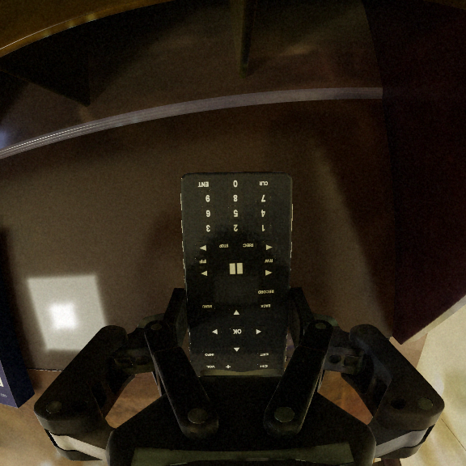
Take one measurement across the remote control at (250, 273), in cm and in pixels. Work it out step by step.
Actual size ~ 5.6 cm
Edge pixels: (183, 274), (290, 273)
Size in pixels = sqrt((290 - 183)**2 + (274 - 273)**2) = 107 px
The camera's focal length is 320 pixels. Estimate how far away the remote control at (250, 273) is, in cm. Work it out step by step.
Depth = focal length * actual size / size in pixels = 320 * 5.6 / 107 = 16.7 cm
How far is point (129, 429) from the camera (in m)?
0.081
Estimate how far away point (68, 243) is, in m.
0.249
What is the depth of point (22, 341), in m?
0.267
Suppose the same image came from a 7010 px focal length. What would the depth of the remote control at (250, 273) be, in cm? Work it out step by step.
Depth = focal length * actual size / size in pixels = 7010 * 5.6 / 107 = 366.9 cm
